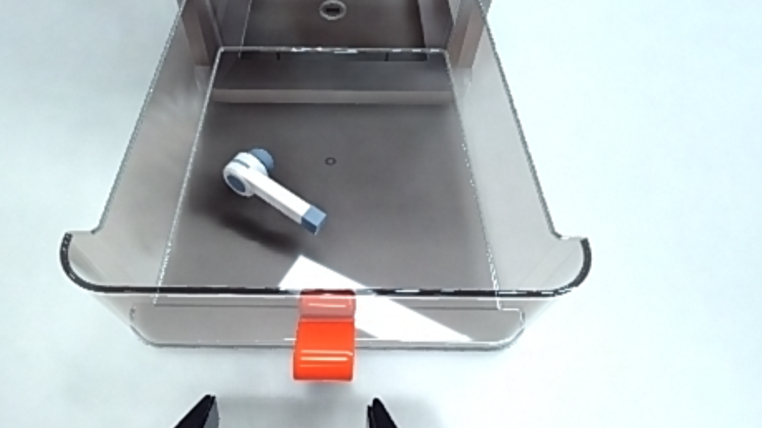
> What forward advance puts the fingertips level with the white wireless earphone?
3.0 inches.
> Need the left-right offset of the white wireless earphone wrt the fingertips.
Left by 0.9 inches.
